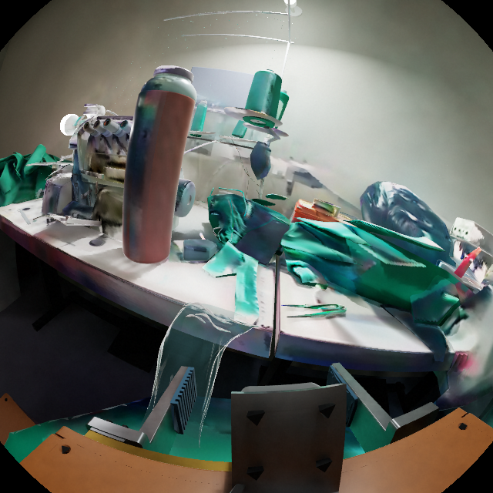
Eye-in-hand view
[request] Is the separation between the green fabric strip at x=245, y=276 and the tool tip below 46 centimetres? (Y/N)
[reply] Y.
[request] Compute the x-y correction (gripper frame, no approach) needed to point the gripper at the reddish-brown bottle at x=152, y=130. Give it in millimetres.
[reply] 129 millimetres to the left, 240 millimetres up.
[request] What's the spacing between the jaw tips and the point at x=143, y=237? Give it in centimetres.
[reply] 25.1 centimetres.
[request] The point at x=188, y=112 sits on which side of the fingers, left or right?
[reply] Left.
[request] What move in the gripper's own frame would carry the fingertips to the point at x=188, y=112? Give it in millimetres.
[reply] 89 millimetres to the left, 276 millimetres up, 116 millimetres forward.
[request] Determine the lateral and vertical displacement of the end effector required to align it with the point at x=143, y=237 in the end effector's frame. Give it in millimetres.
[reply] 158 millimetres to the left, 109 millimetres up.
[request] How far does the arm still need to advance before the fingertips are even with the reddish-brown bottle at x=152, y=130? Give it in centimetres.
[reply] 9.8 centimetres.
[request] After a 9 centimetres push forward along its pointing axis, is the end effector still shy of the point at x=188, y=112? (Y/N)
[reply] Y.
